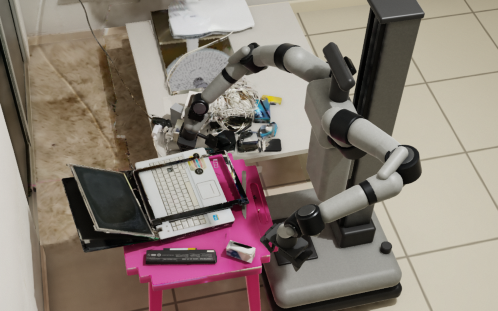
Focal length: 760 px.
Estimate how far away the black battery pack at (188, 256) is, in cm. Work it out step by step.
Actual size ≈ 22.0 cm
Opposite edges: (145, 256), (216, 256)
Size in pixels = 216 - 145 = 71 px
Depth = focal length * actual size / size in pixels = 760 * 22.0 / 71 = 235.5 cm
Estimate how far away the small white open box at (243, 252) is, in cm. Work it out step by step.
Actual size ≈ 9.4 cm
Opposite edges: (226, 246), (254, 256)
Size in pixels = sqrt((254 - 226)^2 + (256 - 246)^2) = 30 px
Depth = focal length * actual size / size in pixels = 760 * 9.4 / 30 = 238.1 cm
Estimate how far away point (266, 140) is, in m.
2.960
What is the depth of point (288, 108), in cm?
309.7
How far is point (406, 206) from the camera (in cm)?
316.3
